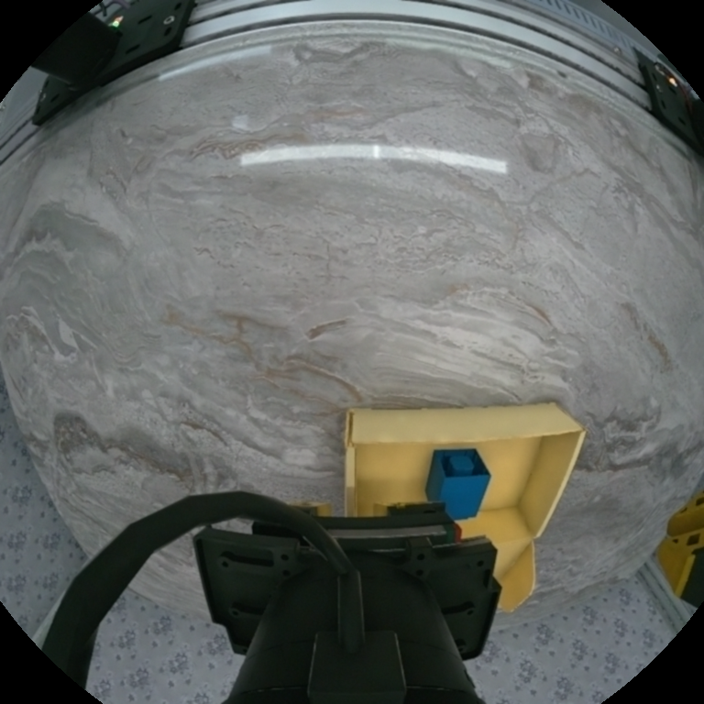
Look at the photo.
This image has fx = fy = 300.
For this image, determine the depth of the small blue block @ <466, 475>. 0.167 m
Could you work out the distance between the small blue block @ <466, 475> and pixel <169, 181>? 0.269 m
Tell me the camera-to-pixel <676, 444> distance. 0.195 m
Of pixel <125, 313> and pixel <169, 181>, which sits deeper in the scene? Pixel <125, 313>
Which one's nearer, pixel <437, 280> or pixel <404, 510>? Pixel <404, 510>
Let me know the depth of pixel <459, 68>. 0.120 m
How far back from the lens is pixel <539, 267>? 0.155 m
